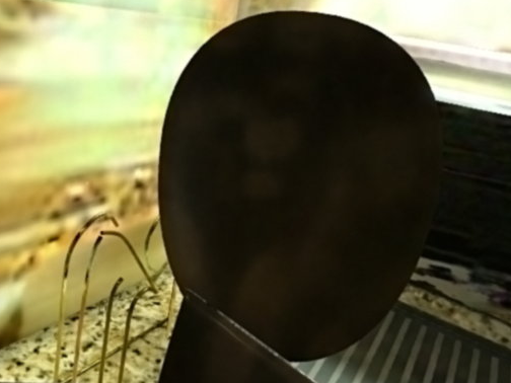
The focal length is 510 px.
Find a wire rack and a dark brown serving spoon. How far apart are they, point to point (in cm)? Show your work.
Wire rack: at (63, 290), depth ~ 41.0 cm
Dark brown serving spoon: at (312, 152), depth ~ 13.8 cm
Difference across the image ~ 18.4 cm
Depth difference = 41.0 - 13.8 = 27.2 cm
Straight-line distance = sqrt(difference across the image**2 + depth difference**2) = sqrt(18.4**2 + 27.2**2) = 32.8 cm
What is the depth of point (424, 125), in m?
0.120
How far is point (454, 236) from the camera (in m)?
0.472
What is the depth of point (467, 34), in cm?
56.1
